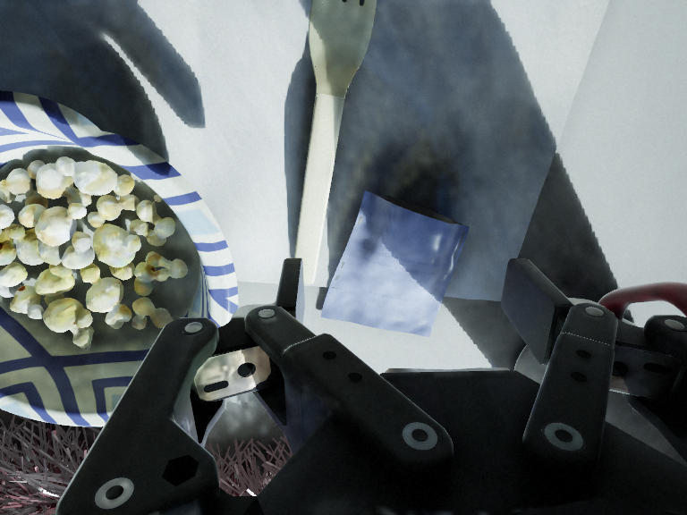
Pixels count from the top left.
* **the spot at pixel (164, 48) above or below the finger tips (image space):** above
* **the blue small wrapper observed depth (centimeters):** 18
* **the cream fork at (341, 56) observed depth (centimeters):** 17
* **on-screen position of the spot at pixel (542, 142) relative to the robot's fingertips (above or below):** above
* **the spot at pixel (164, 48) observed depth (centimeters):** 17
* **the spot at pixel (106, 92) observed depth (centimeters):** 18
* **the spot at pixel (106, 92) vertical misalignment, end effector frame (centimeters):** up by 7
